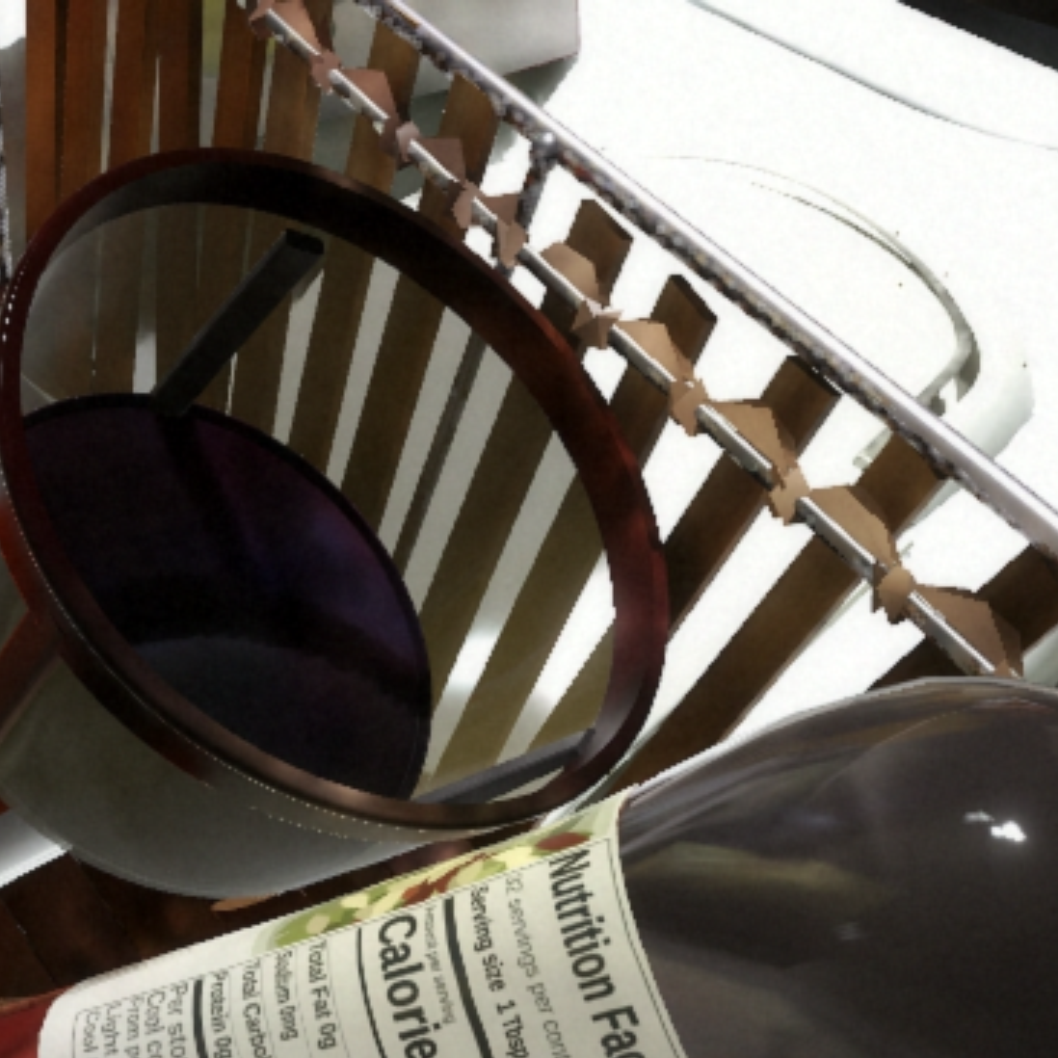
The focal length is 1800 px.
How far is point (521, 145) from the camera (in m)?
0.400
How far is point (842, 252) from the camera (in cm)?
35.4
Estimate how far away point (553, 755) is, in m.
0.218
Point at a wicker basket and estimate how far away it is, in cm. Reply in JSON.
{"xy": [816, 573], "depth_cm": 21.8}
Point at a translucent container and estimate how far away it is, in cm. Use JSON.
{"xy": [330, 414], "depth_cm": 26.1}
